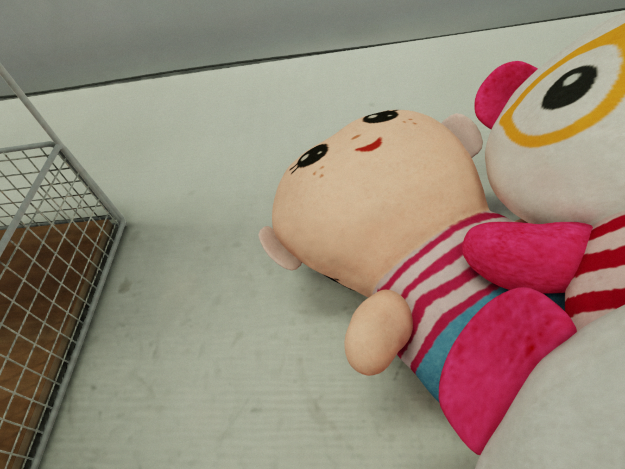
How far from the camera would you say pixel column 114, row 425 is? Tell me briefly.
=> Maybe 0.237 metres.
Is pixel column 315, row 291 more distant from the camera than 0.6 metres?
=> No
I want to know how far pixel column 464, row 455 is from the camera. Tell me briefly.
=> About 0.202 metres from the camera.
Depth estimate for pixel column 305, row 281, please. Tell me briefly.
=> Maybe 0.273 metres.
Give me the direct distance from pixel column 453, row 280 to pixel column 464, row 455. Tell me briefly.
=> 0.091 metres
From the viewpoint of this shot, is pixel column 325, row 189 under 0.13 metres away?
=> No
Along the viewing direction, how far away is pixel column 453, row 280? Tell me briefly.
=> Roughly 0.176 metres from the viewpoint.
